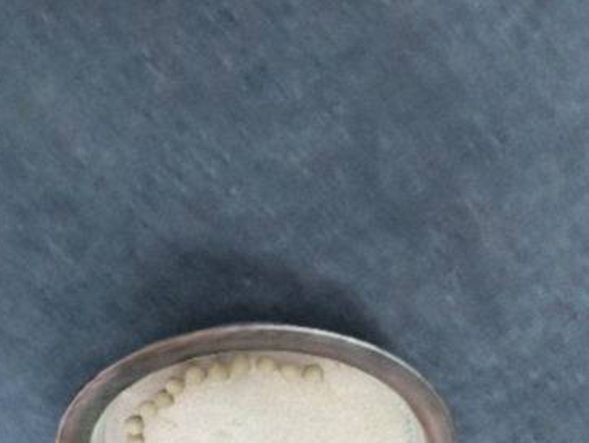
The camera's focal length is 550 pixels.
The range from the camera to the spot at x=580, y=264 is 19 centimetres.
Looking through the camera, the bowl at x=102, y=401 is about 16 centimetres away.
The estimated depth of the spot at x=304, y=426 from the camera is 18 centimetres.
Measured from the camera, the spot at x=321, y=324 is 20 centimetres away.
